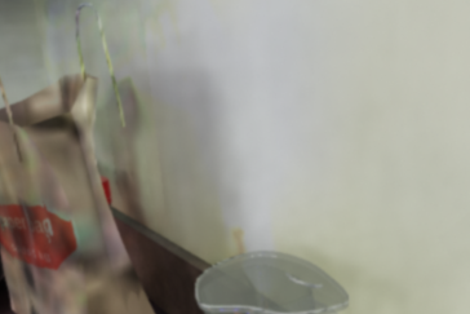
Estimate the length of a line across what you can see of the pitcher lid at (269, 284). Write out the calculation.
Real size ~ 11.7 cm
Edge pixels: (198, 276), (347, 293)
Size in pixels = sqrt((347 - 198)**2 + (293 - 276)**2) = 150 px
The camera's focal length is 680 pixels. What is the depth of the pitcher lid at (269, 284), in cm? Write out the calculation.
Distance from the camera = focal length * real size / size in pixels = 680 * 11.7 / 150 = 53.0 cm
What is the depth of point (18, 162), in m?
0.666
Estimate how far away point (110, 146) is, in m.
1.044
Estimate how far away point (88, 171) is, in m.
0.633
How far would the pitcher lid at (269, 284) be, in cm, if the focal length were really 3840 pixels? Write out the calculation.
Distance from the camera = focal length * real size / size in pixels = 3840 * 11.7 / 150 = 299.5 cm
